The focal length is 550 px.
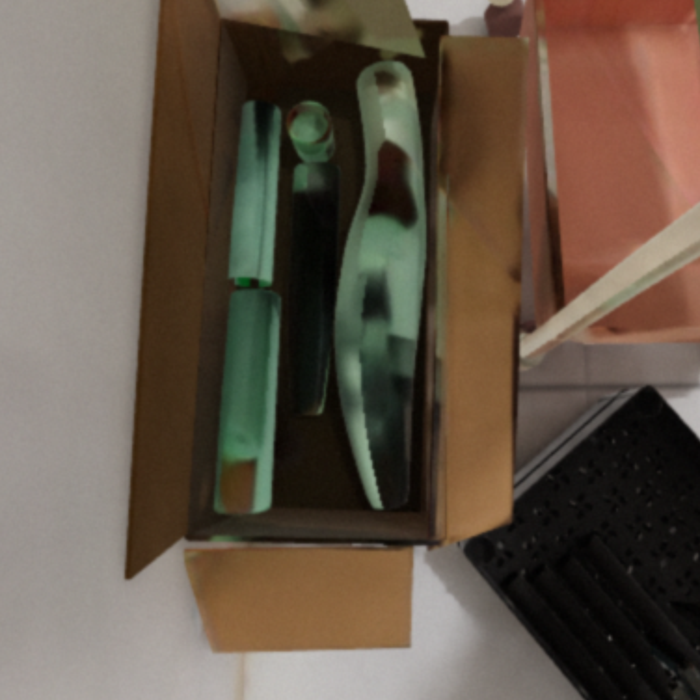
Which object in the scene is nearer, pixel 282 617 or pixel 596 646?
pixel 282 617

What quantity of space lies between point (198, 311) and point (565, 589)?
0.337 metres

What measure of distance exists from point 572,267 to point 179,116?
307 mm

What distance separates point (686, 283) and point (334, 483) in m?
0.327

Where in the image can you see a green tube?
(252, 416)

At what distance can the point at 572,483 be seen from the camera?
0.433 meters

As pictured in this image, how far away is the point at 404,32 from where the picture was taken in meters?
0.369

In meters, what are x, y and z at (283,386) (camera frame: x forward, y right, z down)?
(0.414, -0.049, 0.028)

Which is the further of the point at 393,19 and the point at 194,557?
the point at 393,19

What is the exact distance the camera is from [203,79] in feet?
1.163

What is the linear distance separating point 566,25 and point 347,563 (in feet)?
1.599

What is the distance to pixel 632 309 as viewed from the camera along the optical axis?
0.430 metres

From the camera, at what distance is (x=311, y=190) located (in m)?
0.413

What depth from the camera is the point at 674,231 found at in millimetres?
195

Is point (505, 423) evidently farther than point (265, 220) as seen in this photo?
No

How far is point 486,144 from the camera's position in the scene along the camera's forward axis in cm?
37.4

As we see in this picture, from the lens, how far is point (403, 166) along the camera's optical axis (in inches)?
15.35

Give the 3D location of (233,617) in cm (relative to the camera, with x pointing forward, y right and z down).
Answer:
(33.9, -7.1, 16.4)
